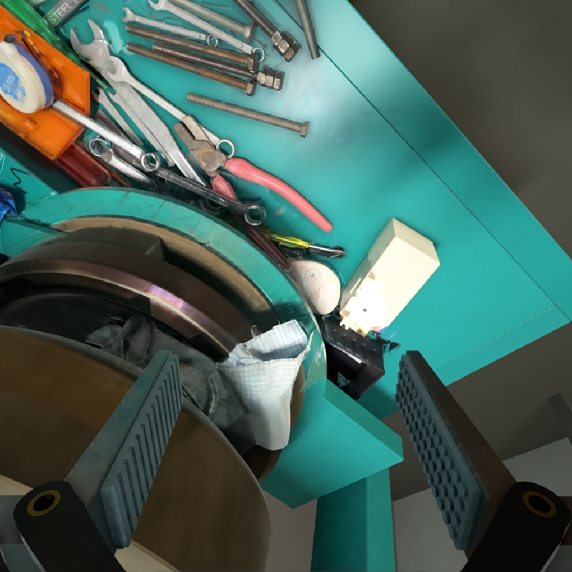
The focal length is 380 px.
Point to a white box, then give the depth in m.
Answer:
(374, 291), 0.486 m

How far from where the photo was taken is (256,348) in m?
0.373

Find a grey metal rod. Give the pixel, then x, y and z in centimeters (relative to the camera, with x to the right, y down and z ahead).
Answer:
[308, 35], at (2.3, -26.1, 39.4)

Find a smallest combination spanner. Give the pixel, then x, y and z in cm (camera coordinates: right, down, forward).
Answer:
(138, 19), at (-16.3, -29.5, 41.9)

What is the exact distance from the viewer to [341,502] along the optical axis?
23.78 inches

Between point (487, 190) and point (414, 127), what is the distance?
11.9 cm

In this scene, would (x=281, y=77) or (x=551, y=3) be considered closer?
(x=281, y=77)

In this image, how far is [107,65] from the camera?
446mm

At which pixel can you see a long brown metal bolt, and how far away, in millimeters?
[229, 79], 428 millimeters

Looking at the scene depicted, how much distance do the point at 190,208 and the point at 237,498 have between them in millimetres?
266

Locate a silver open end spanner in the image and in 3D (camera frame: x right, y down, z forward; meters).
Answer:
[102, 49], at (-0.213, -0.274, 0.438)

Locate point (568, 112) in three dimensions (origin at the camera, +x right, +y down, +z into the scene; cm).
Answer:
(83.2, -51.1, 111.4)

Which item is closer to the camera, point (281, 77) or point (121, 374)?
point (121, 374)

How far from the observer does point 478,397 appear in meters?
1.751

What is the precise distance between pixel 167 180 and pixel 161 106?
0.302 ft

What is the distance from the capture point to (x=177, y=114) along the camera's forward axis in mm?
462

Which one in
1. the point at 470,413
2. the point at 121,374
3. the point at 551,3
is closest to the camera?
the point at 121,374

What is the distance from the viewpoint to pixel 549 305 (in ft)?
1.711

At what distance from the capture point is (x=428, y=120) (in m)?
0.427

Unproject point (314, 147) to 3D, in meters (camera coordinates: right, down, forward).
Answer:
(0.035, -0.170, 0.463)

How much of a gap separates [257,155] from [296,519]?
1796mm

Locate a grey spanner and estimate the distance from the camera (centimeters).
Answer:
(112, 111), 47.7 centimeters

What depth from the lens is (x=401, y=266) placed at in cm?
46.0
